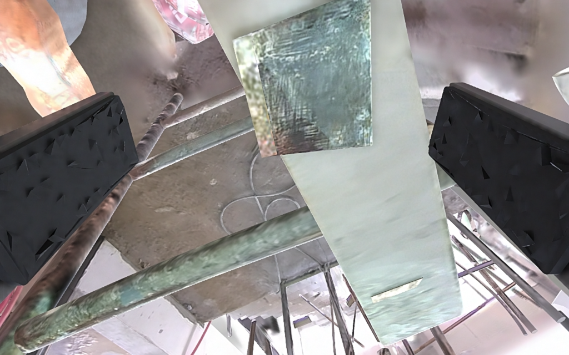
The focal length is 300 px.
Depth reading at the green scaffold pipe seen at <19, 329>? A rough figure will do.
Close to 37 cm.
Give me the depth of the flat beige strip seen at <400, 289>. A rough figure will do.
About 32 cm.
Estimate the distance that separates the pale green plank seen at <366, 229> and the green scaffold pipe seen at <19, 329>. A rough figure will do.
Roughly 45 cm in a straight line.
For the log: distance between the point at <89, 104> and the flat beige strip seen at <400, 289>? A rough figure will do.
Approximately 34 cm.
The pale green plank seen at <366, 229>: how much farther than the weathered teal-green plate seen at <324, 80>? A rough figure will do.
The pale green plank seen at <366, 229> is 8 cm farther back.
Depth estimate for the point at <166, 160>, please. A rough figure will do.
It's about 72 cm away.
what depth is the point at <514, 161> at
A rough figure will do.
6 cm, roughly.
